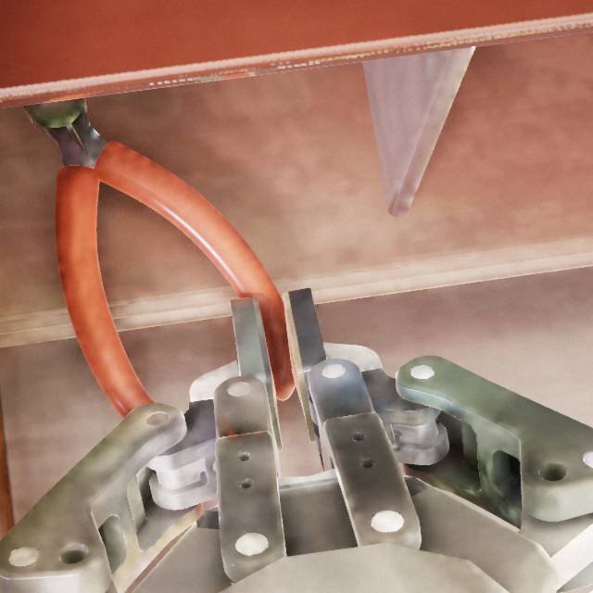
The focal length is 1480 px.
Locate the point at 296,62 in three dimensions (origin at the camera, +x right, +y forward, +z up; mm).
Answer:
(0, 281, 44)

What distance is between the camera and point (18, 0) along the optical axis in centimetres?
28.0

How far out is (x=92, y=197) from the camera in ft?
1.224

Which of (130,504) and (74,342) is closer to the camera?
(130,504)

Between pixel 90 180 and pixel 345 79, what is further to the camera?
pixel 345 79

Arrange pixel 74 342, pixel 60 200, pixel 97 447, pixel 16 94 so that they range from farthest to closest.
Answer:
pixel 74 342 → pixel 60 200 → pixel 97 447 → pixel 16 94

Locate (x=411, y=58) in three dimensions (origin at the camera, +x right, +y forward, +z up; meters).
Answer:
(0.026, 0.334, 0.054)

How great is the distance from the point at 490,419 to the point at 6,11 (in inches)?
4.94

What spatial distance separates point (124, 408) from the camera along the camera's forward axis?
0.360 metres

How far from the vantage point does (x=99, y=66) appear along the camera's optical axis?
278 millimetres

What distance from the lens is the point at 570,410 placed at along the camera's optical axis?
1.336 ft

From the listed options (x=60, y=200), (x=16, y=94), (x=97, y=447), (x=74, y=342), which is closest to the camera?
(x=16, y=94)

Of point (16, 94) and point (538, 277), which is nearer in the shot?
point (16, 94)

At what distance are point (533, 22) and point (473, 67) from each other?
13.8 centimetres

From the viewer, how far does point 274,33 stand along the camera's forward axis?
0.921 ft

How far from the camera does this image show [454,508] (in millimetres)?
286

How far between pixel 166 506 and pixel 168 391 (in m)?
0.083

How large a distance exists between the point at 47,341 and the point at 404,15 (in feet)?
0.543

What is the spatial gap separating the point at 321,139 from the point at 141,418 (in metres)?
0.125

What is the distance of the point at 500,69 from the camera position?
421mm

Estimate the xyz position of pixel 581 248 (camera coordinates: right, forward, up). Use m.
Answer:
(0.079, 0.412, 0.013)

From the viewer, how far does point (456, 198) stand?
1.353 ft

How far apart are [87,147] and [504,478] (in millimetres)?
138
